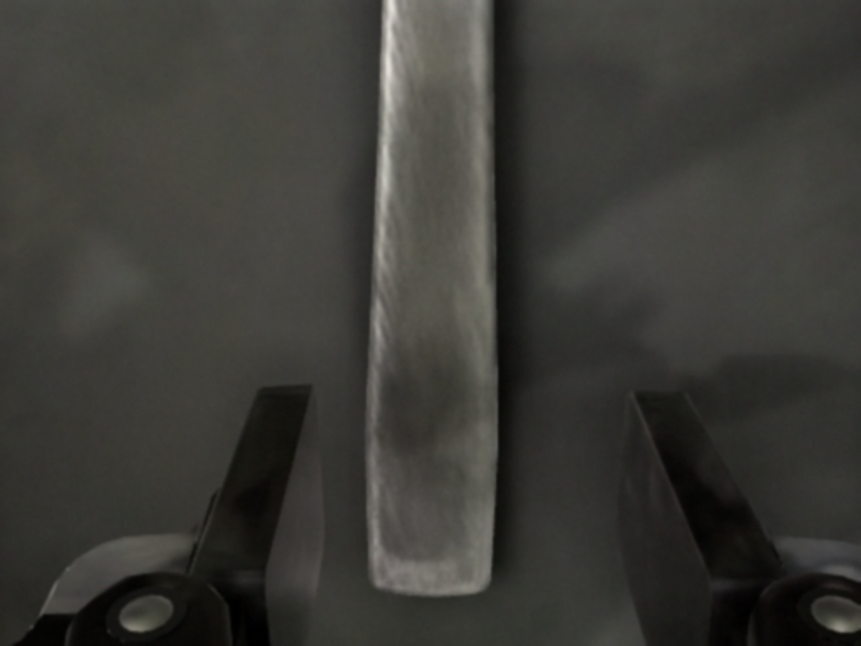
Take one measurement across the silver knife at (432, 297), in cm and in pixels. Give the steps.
Physical size ≈ 1.5 cm
Edge pixels: (372, 297), (496, 297)
Size in pixels = 496 - 372 = 124 px
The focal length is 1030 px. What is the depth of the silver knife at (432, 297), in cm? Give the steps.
Distance from the camera = focal length * physical size / size in pixels = 1030 * 1.5 / 124 = 12.5 cm
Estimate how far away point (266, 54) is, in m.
0.113
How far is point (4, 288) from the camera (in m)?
0.128
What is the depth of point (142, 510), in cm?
14.8
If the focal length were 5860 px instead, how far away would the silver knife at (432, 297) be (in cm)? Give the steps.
Distance from the camera = focal length * physical size / size in pixels = 5860 * 1.5 / 124 = 70.9 cm
